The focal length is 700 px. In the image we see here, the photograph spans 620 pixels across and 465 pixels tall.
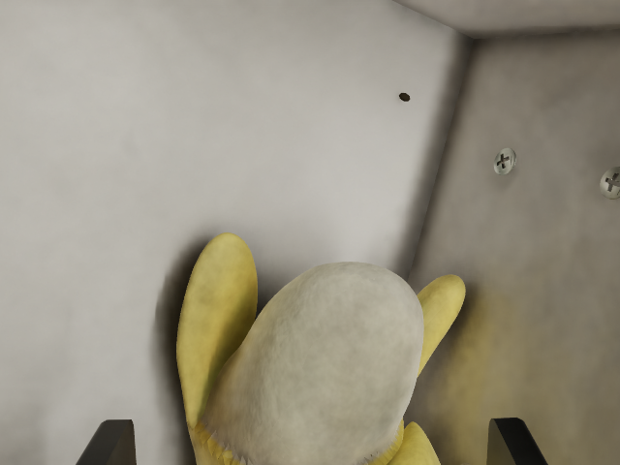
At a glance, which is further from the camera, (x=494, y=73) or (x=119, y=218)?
(x=494, y=73)

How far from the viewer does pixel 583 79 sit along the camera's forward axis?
0.191 m

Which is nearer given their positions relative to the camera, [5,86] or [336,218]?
[5,86]

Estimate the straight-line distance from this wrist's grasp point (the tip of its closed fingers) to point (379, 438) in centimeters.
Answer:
2.5

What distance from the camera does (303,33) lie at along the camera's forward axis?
203 millimetres

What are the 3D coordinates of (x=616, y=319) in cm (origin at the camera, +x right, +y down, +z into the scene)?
(7.5, 2.1, 16.9)

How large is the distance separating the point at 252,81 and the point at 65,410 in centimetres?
10.4

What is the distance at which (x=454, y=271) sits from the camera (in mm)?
220

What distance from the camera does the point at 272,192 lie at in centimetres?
20.8

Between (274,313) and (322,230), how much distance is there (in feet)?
0.160

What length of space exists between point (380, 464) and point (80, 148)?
111 mm

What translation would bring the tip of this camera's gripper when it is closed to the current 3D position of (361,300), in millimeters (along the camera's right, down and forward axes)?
(12, -30, 11)

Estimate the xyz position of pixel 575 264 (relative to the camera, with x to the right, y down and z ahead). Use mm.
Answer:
(70, 9, 182)

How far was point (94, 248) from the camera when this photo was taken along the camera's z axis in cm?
18.6

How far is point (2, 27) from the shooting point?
0.166 m

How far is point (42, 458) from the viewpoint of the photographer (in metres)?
0.189

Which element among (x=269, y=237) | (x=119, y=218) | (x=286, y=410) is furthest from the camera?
(x=269, y=237)

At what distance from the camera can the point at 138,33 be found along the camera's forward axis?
7.12 inches

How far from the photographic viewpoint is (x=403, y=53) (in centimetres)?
22.1

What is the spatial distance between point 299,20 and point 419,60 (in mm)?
45

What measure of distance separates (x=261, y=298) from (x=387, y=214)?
51 millimetres

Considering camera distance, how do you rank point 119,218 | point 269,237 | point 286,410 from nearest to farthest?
point 286,410
point 119,218
point 269,237

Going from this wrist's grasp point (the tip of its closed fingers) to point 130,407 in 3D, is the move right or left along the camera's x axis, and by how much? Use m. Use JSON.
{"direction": "left", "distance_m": 0.052}

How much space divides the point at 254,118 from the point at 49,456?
0.109 metres

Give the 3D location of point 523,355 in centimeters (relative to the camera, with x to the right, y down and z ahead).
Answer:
(5.9, 3.4, 19.1)

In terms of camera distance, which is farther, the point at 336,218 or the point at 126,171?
the point at 336,218
